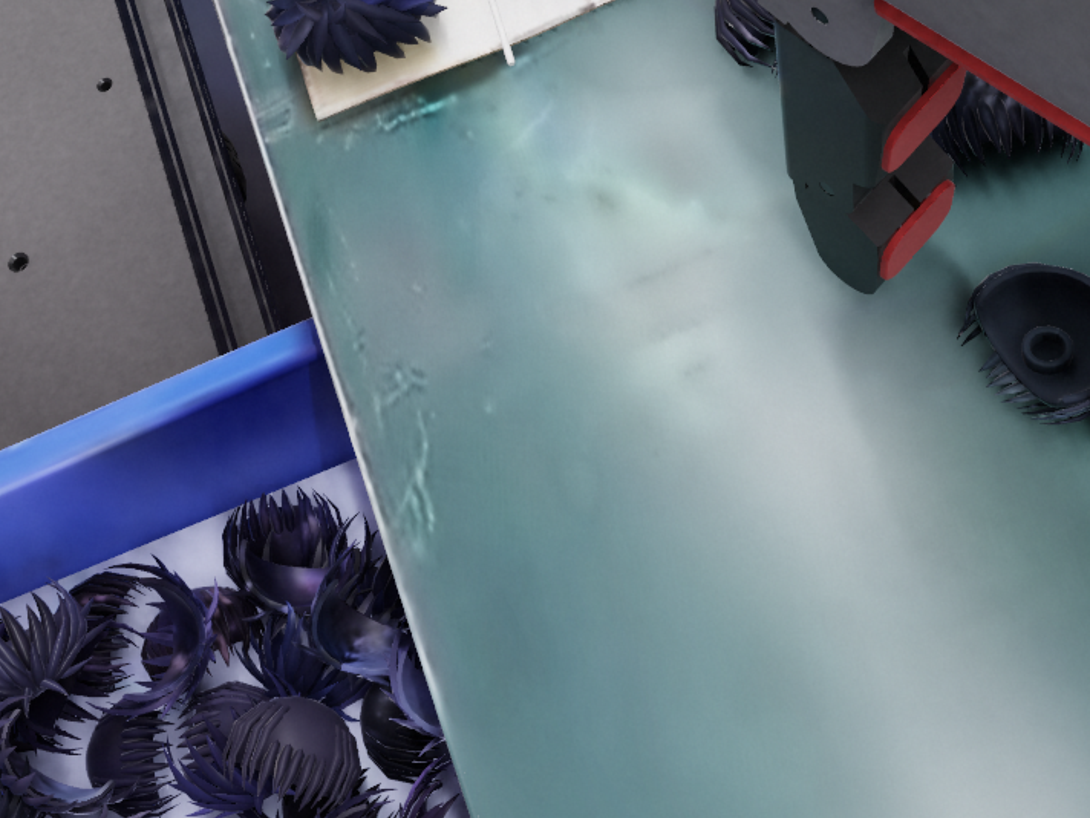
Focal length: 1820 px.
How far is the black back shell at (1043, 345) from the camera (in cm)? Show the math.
Actual span: about 4.7 cm
Edge pixels: (1015, 402), (1080, 272)
Apparent span = sqrt((1080 - 1015)^2 + (402 - 272)^2) = 145 px
Distance from the camera = focal length * actual span / apparent span = 1820 * 4.7 / 145 = 59.0 cm
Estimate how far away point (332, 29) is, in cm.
66.9
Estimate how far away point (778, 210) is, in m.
0.65
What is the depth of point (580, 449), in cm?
62.9
